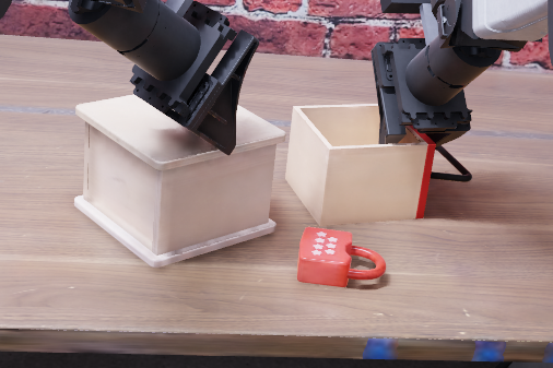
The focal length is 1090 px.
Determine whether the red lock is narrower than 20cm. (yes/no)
Yes
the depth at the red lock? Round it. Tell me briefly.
Its depth is about 102cm.
